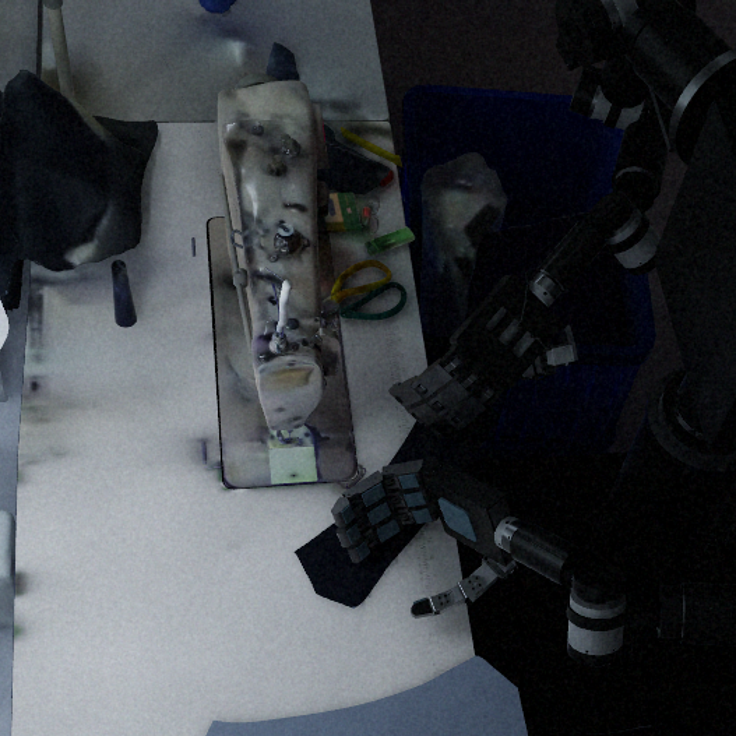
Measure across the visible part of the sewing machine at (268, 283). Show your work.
True size ≈ 17.7 cm
Edges: (213, 288), (333, 279)
Apparent size = √((333 - 213)² + (288 - 279)²) = 120 px
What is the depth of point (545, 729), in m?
2.084
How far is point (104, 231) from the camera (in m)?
1.955
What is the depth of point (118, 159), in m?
2.006
